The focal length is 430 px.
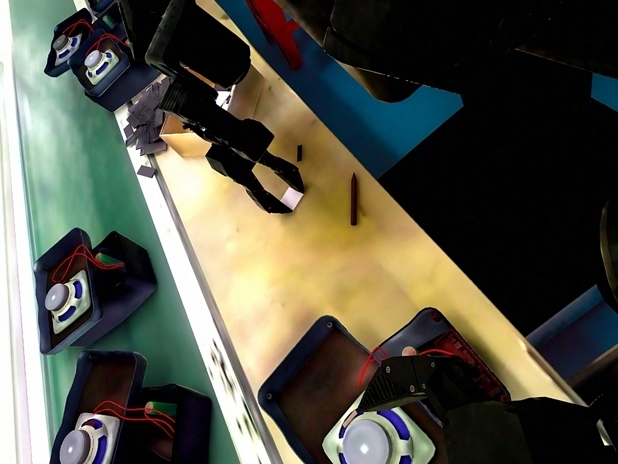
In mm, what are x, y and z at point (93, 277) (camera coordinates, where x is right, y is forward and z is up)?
(-420, 846, -88)

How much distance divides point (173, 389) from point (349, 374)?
332 millimetres

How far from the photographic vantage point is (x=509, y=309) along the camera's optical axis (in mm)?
964

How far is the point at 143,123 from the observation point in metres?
1.130

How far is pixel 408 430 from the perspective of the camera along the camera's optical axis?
46.6 cm

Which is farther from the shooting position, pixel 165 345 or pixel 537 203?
pixel 537 203

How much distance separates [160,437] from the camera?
716 millimetres

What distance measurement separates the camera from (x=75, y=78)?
1530mm

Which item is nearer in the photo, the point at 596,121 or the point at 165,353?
the point at 165,353

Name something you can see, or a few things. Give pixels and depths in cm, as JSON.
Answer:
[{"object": "red stool", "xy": [276, 16], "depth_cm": 195.2}]

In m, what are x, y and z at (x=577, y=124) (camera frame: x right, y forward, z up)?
(0.533, 0.864, 0.214)

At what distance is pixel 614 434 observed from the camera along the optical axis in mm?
210

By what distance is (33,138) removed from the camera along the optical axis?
58.82 inches

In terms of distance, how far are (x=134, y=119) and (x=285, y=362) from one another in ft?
2.895

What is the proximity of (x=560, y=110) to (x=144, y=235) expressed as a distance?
892mm

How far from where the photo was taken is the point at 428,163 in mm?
1209

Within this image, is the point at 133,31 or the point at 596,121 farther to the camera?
the point at 596,121

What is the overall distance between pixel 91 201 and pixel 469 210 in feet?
3.241
